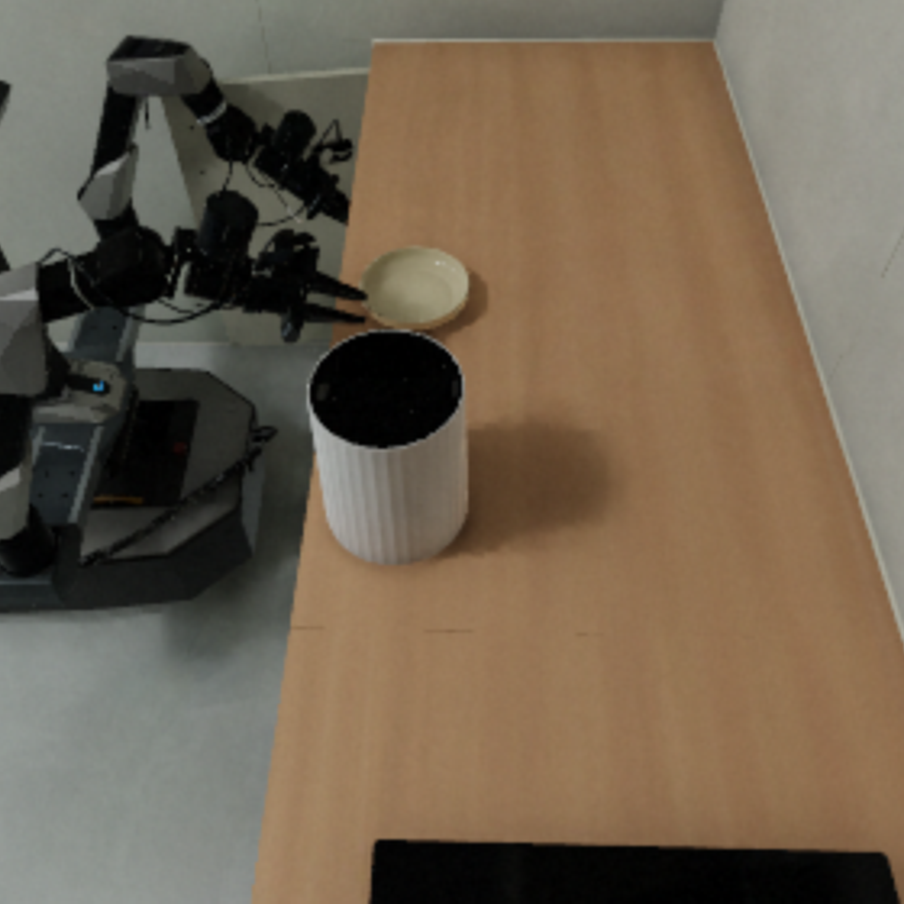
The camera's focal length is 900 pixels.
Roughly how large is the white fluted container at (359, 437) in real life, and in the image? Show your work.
Physical span ≈ 23.9 cm
Edges: (382, 329), (394, 564)
Span in the image = √((394 - 382)² + (564 - 329)²) = 235 px
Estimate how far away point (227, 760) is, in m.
1.567
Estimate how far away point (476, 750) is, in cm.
80.3
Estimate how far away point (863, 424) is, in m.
0.962
